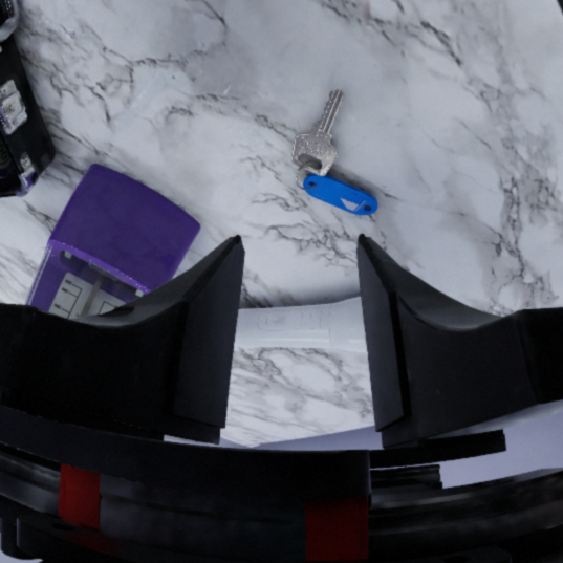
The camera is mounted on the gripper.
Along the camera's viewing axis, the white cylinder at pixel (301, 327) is 11.3 inches out.
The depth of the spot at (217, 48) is 6.4 inches.
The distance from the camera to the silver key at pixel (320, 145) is 7.6 inches.
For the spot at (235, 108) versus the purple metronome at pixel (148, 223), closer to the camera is the spot at (235, 108).
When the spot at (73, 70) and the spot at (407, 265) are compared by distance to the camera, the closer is the spot at (73, 70).
